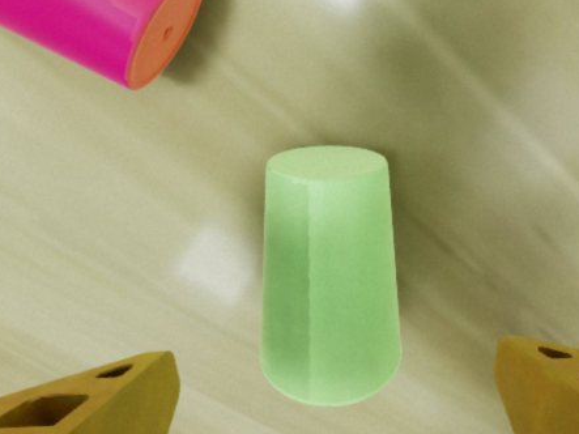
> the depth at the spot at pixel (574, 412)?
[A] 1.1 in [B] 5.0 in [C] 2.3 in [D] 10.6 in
C
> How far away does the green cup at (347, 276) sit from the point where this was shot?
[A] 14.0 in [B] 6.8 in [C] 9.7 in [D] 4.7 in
D
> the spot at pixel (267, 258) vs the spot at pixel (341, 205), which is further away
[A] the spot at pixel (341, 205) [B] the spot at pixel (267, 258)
B
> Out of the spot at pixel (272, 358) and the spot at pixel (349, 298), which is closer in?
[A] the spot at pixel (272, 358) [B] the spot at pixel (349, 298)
B
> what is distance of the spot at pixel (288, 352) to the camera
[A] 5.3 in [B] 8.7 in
A
